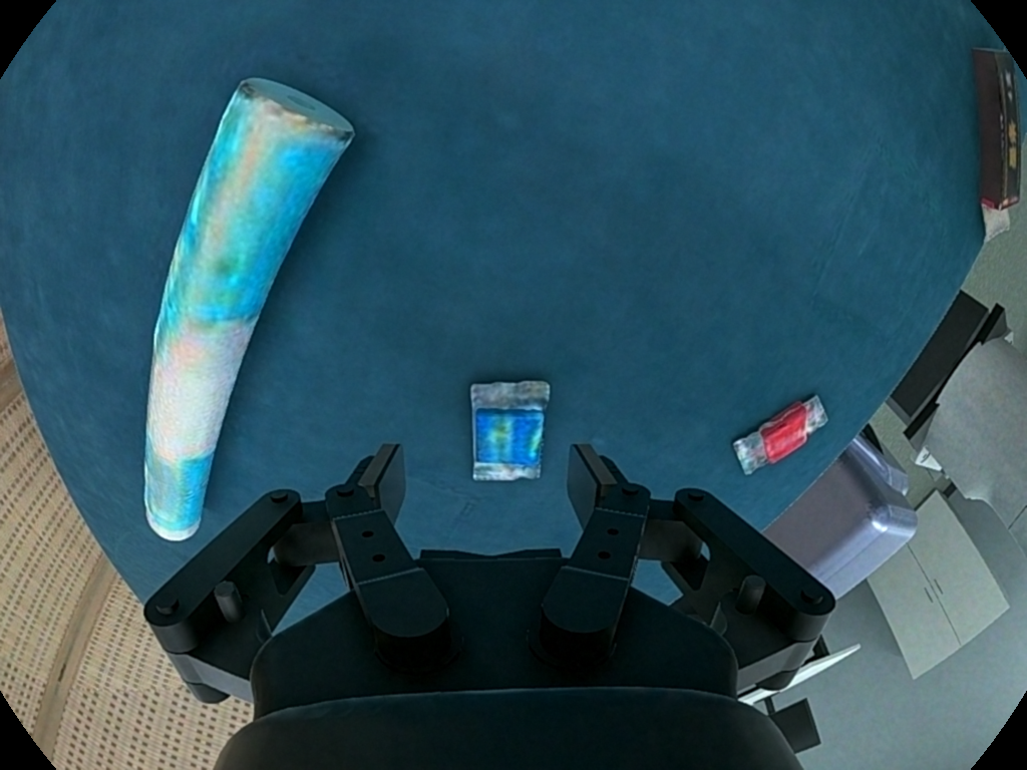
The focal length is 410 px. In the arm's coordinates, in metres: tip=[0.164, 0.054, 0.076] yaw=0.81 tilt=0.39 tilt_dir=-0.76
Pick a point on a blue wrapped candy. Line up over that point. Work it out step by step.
Blue wrapped candy: at (510, 425)
Where the gripper would land: (485, 375)
Offset right in the image ≈ 0.013 m
Offset up in the image ≈ -0.022 m
Image right, in the arm's axes = (cos(yaw), sin(yaw)) = (cos(0.81), sin(0.81)) = (0.689, 0.724)
Image up, in the arm's axes = (-sin(yaw), cos(yaw)) = (-0.724, 0.689)
Move = offset right × image right + offset up × image up = 0.013 × (0.689, 0.724) + (-0.022) × (-0.724, 0.689) = (0.025, -0.006) m
Goal = tip + move = (0.164, 0.054) + (0.025, -0.006) = (0.189, 0.048) m
Length of the move = √(0.025² + (-0.006)²) = 0.026 m
Lined up before moving (within 0.02 m)? 0.026 ≥ 0.02, so no
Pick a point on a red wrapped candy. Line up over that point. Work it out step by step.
Red wrapped candy: at (767, 439)
Where the gripper would land: (485, 375)
Offset right in the image ≈ 0.180 m
Offset up in the image ≈ -0.040 m
Image right, in the arm's axes = (cos(yaw), sin(yaw)) = (cos(0.81), sin(0.81)) = (0.689, 0.724)
Image up, in the arm's axes = (-sin(yaw), cos(yaw)) = (-0.724, 0.689)
Move = offset right × image right + offset up × image up = 0.180 × (0.689, 0.724) + (-0.040) × (-0.724, 0.689) = (0.153, 0.103) m
Goal = tip + move = (0.164, 0.054) + (0.153, 0.103) = (0.317, 0.157) m
Length of the move = √(0.153² + 0.103²) = 0.184 m
Lined up before moving (within 0.02 m)? 0.184 ≥ 0.02, so no
